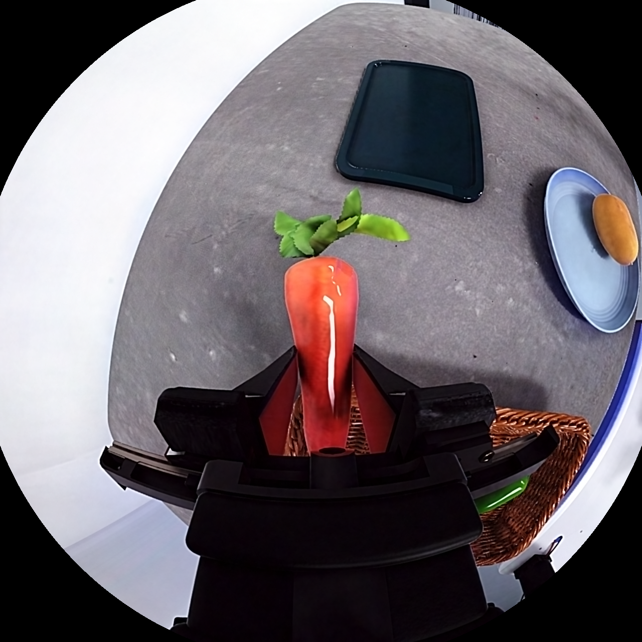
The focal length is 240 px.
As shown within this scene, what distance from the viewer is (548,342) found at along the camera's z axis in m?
0.164

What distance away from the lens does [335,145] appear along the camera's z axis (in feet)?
0.744

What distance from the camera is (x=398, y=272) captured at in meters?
0.210

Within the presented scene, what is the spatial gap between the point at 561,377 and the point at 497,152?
0.872 ft

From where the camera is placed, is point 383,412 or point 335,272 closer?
point 383,412

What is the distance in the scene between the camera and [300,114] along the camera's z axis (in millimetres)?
240

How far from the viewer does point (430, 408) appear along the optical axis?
0.179 ft

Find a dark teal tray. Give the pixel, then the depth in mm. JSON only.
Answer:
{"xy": [419, 122], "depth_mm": 194}

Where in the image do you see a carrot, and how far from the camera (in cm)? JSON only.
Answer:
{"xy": [326, 397], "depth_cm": 11.8}

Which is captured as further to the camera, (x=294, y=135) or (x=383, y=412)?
(x=294, y=135)

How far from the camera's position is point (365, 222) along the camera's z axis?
0.108m

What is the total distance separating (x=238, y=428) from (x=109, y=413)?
59.9 cm

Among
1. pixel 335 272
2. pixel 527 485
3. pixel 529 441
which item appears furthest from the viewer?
pixel 527 485

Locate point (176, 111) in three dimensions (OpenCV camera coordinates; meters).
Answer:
(-0.241, -0.350, 0.232)

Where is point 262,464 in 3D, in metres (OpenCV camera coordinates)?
(-0.019, 0.046, 0.064)

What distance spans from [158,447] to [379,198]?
500mm

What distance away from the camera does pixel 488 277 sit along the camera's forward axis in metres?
0.185

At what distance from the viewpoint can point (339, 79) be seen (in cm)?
22.5

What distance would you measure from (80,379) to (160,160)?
43.9cm
